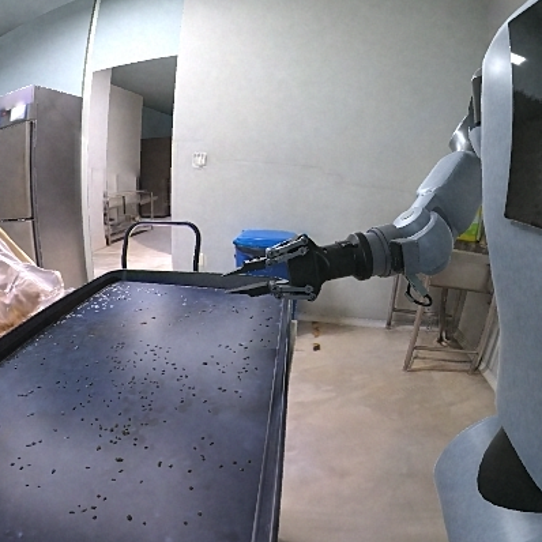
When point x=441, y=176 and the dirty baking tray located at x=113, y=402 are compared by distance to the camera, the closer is the dirty baking tray located at x=113, y=402.
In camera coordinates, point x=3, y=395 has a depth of 10 inches.
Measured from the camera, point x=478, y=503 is 7 inches away.
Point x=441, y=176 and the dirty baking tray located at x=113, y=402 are 22 inches apart.
